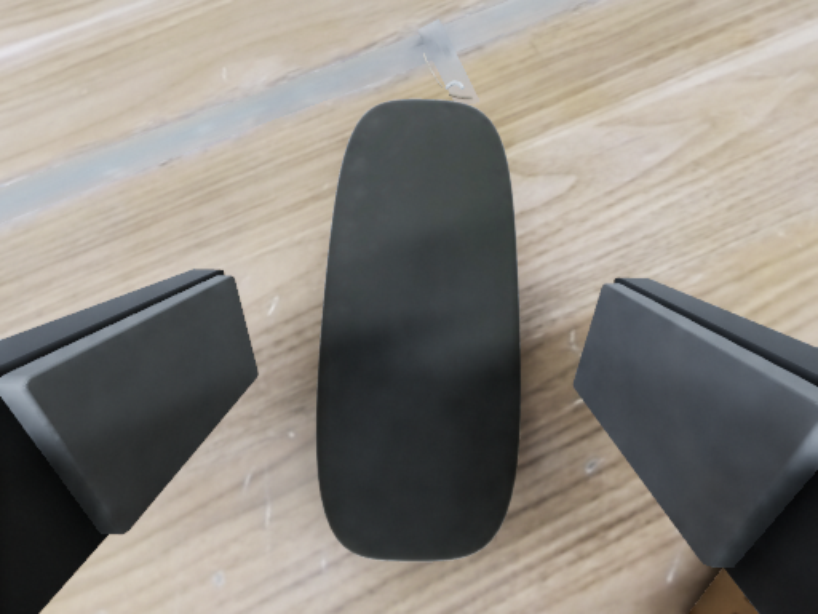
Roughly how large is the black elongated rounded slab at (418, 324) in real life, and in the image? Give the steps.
Actual size ≈ 15.3 cm
Endpoints: (418, 99), (418, 561)
Size in pixels = 561 - 99 = 462 px
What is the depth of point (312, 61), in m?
0.154
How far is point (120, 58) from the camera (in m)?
0.159
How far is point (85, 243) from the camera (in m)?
0.137
